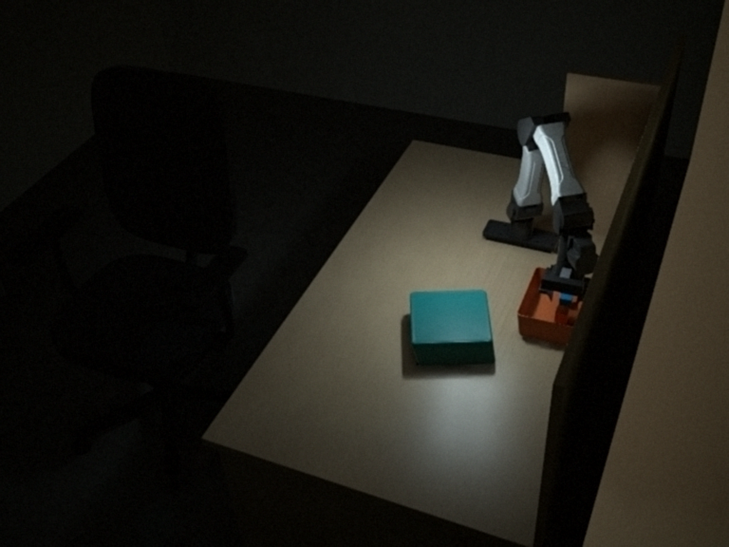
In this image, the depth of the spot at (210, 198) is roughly 8.4 ft.
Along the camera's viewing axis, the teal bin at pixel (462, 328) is 6.7 ft out.
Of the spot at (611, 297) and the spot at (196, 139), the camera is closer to the spot at (611, 297).
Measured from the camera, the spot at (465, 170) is 8.7 ft away.
